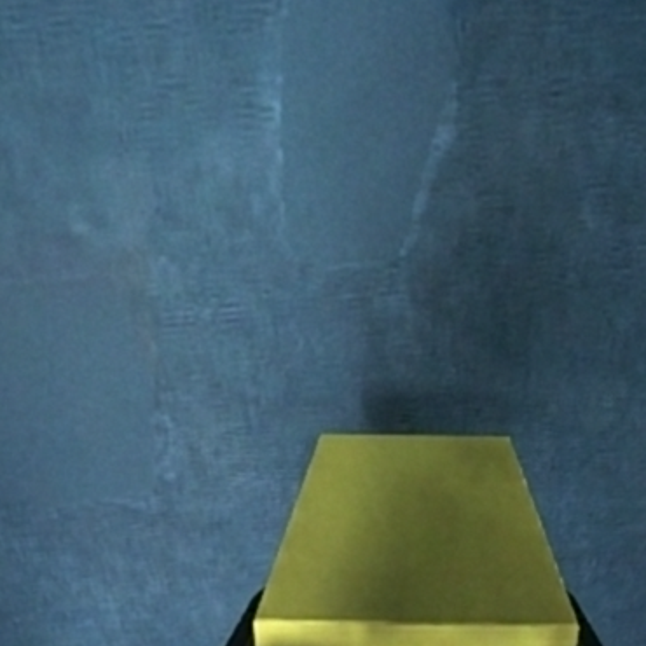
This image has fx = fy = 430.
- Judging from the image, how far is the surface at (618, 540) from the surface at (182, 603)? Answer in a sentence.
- A straight line from the surface at (618, 540) to the surface at (182, 603) would be 9.5 inches long.
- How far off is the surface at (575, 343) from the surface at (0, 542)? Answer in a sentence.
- Between the surface at (0, 542) and the surface at (575, 343), the distance is 12.3 inches.
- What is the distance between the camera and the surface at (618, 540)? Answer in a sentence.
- The range from the camera to the surface at (618, 540) is 8.7 inches.
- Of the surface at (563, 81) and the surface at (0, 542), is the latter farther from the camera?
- Yes.
